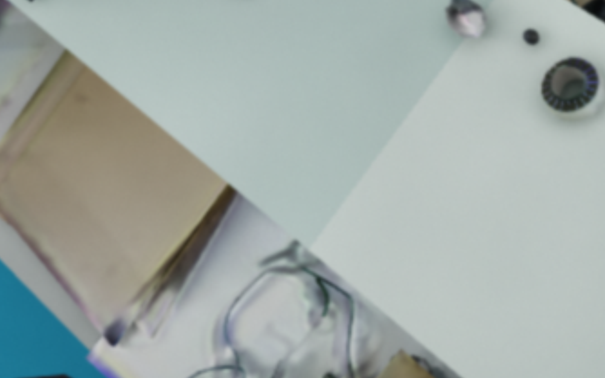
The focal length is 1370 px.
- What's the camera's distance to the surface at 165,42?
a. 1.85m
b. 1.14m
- a.
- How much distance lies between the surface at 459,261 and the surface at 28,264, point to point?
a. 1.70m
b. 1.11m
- b.
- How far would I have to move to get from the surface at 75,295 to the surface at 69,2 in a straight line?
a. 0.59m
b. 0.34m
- a.
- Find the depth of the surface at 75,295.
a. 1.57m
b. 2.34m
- b.
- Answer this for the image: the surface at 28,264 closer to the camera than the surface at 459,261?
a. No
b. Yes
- a.
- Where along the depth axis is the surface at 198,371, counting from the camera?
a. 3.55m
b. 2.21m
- b.
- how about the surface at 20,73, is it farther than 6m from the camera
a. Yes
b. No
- b.
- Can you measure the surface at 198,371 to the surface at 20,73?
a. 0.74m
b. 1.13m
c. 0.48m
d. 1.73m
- a.
